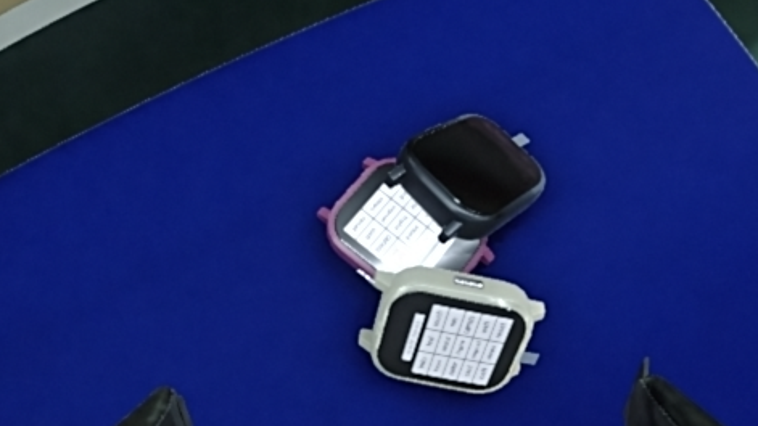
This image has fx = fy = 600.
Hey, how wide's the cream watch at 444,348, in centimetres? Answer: 4.7 cm
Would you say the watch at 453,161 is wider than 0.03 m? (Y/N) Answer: Y
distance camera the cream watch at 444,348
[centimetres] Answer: 17.9 cm
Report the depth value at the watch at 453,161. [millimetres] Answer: 197 mm
